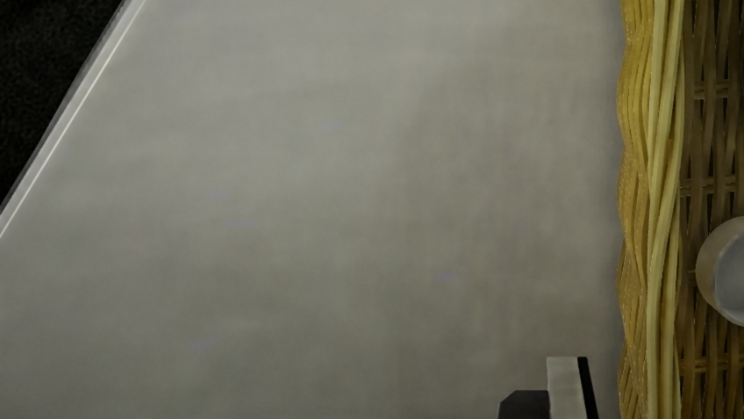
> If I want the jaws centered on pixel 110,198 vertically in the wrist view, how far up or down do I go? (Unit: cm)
0.7 up
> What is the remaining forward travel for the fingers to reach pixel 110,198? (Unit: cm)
9.6
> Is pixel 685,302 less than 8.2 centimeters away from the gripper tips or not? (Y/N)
N
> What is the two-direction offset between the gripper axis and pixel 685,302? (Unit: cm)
2.2 right and 3.2 down
